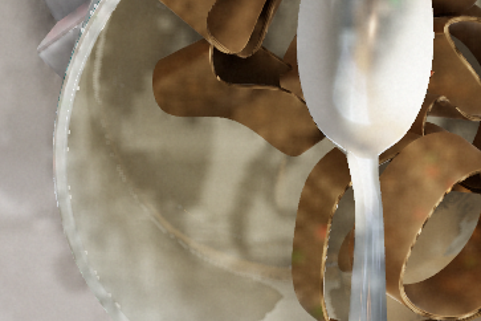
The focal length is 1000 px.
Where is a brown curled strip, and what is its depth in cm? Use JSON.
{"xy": [448, 293], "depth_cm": 24.2}
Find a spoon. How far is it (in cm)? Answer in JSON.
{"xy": [339, 16], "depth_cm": 21.8}
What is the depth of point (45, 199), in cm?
30.1
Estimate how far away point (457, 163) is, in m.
0.231
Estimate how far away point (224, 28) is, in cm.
22.2
